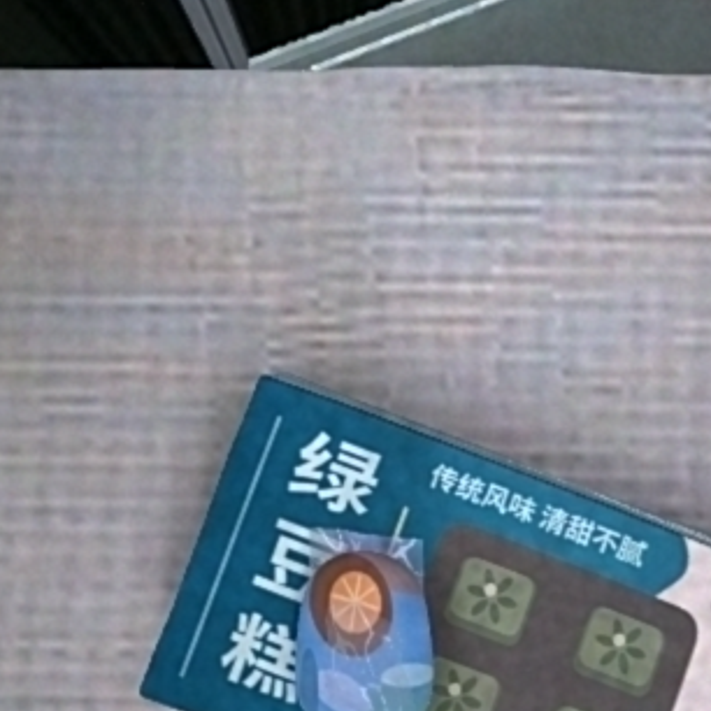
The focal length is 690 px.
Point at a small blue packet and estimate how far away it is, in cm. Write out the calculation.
Pixel: (361, 679)
Opposite edges: (295, 649), (431, 660)
Size in the image = sqrt((431 - 295)^2 + (660 - 649)^2) = 136 px
True size ≈ 3.6 cm
Depth = focal length * true size / size in the image = 690 * 3.6 / 136 = 18.3 cm
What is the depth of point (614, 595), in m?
0.19
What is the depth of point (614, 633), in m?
0.19
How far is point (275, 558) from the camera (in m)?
0.19
